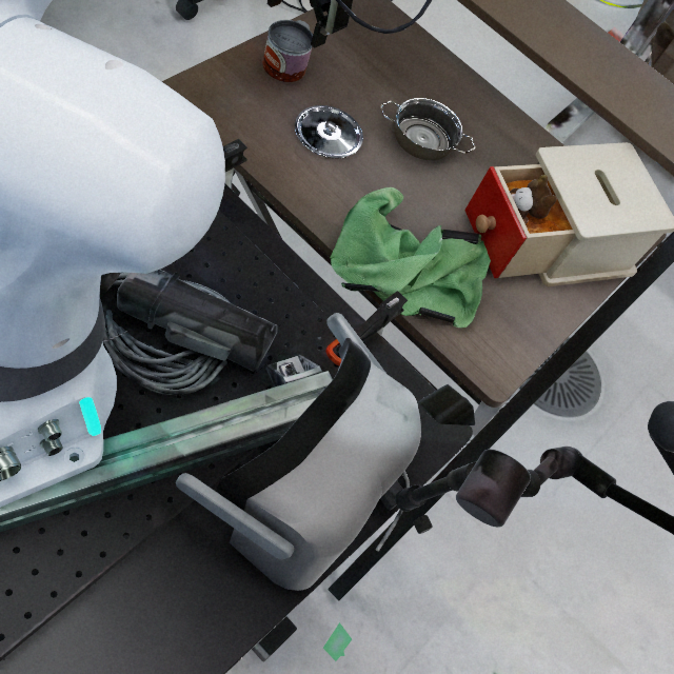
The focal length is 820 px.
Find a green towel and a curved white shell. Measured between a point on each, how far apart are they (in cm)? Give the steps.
Green towel: at (423, 279), depth ≈ 104.3 cm
Curved white shell: at (285, 514), depth ≈ 63.4 cm
Gap across the image ≈ 25.7 cm
Depth gap = 104.3 − 63.4 = 40.9 cm
Straight-line distance = √(gap across the image² + depth gap²) = √(25.7² + 40.9²) = 48.3 cm
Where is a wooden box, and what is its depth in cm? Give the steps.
Position in the image: (608, 223)
Edges: (471, 226), (665, 202)
Apparent span = √((665 − 471)² + (226 − 202)²) = 195 px
Physical span ≈ 25.9 cm
Distance from the camera = focal length × physical span / apparent span = 820 × 25.9 / 195 = 108.9 cm
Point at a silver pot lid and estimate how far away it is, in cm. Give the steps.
Position in the image: (326, 124)
Edges: (295, 120), (362, 142)
Apparent span = √((362 − 295)² + (142 − 120)²) = 71 px
Physical span ≈ 9.8 cm
Distance from the camera = focal length × physical span / apparent span = 820 × 9.8 / 71 = 113.2 cm
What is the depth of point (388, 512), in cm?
81.6
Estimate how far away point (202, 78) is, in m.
1.148
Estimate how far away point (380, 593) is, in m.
1.571
